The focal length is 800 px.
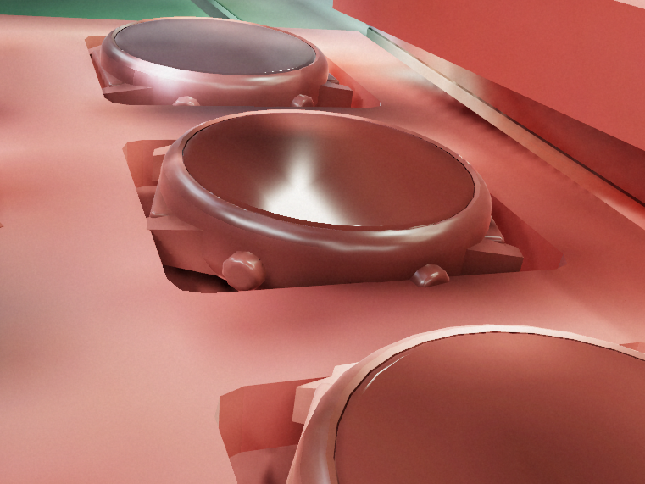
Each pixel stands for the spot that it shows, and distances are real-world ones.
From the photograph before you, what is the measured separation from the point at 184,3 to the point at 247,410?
0.273 m

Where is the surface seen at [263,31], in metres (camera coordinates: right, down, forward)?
(-0.014, -0.050, 0.191)

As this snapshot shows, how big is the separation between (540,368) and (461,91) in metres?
0.125

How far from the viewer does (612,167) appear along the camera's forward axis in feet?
0.485

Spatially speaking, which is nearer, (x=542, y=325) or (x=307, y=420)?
(x=307, y=420)

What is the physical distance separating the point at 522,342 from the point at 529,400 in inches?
0.40

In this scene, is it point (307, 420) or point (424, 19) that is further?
point (424, 19)

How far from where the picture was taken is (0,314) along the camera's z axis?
0.087 m

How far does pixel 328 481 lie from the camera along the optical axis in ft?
0.208

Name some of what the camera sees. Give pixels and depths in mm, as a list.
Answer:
- watch case (302, 183): 114 mm

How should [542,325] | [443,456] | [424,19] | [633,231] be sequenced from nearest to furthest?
[443,456], [542,325], [633,231], [424,19]

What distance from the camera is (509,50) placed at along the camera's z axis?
5.18 inches

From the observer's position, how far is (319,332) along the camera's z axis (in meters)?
0.092

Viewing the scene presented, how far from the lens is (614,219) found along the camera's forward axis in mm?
132

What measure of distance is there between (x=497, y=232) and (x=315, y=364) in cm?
4.4

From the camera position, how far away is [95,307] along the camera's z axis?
0.090 m

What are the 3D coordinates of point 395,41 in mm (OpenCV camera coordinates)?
(20, -56, 225)

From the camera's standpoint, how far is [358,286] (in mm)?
102
